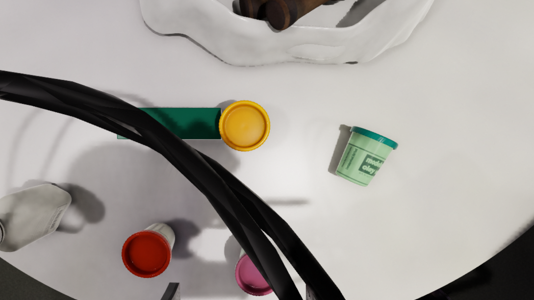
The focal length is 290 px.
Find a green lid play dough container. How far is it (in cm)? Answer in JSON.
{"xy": [370, 158], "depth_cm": 29.6}
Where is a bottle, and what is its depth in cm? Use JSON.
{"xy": [36, 204], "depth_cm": 28.4}
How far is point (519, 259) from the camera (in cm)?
110.7
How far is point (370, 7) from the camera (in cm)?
31.5
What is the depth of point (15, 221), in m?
0.264
